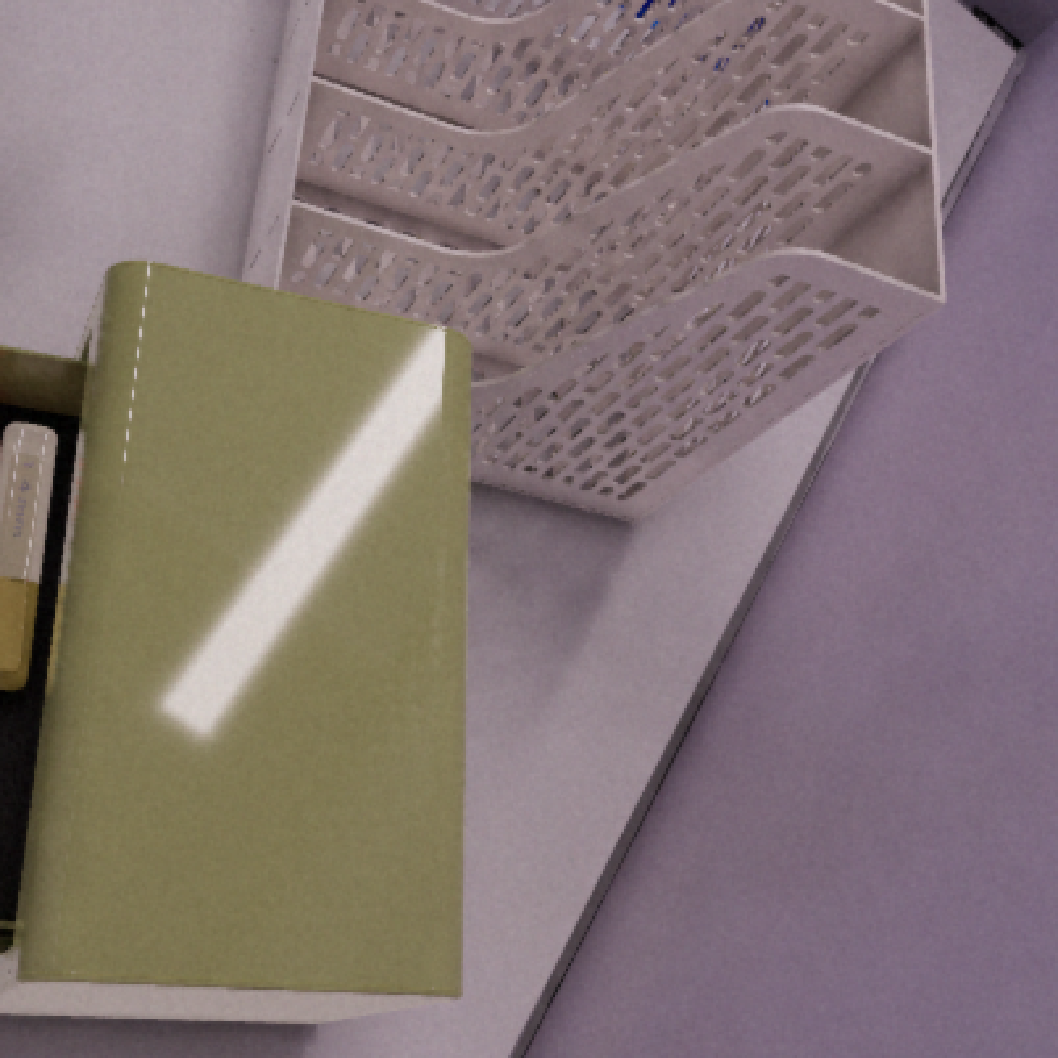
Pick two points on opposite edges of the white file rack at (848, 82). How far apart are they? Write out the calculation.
Physical span ≈ 35.4 cm
Edges: (255, 200), (938, 200)
Span in pixels = 938 - 255 = 683 px
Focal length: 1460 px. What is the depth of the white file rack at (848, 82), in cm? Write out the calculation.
Depth = focal length * physical span / span in pixels = 1460 * 35.4 / 683 = 75.7 cm
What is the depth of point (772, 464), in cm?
94.3
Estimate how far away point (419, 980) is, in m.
0.531
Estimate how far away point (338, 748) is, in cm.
54.9
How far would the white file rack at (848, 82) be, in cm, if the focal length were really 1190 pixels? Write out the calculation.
Depth = focal length * physical span / span in pixels = 1190 * 35.4 / 683 = 61.7 cm
